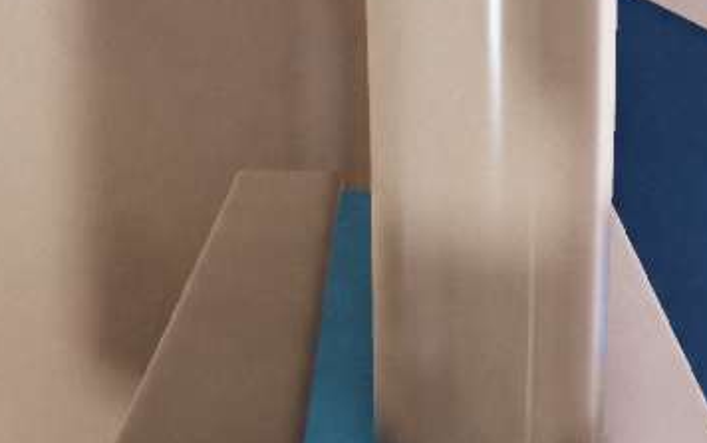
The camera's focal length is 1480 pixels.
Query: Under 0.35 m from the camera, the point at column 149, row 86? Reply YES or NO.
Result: YES
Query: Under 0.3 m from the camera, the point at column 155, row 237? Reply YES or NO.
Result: YES
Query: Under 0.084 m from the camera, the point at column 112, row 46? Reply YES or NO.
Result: NO
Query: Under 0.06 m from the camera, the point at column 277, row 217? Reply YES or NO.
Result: NO
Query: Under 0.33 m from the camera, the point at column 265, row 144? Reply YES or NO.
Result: YES
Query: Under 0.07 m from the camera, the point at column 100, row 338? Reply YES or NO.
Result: NO
